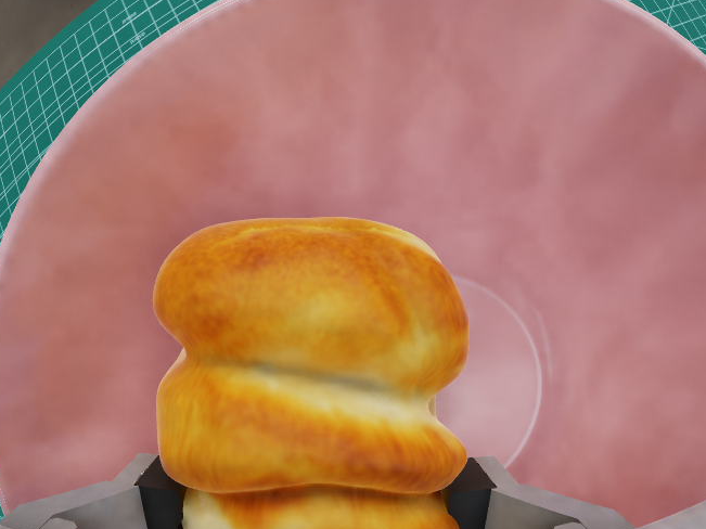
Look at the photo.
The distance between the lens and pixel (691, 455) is 9.1 centimetres.
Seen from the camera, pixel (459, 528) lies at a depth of 6.8 centimetres.
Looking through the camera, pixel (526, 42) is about 6.9 centimetres away.
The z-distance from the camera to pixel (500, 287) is 13.8 centimetres.
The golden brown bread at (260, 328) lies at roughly 6.0 centimetres from the camera.
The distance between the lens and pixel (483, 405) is 14.2 centimetres.
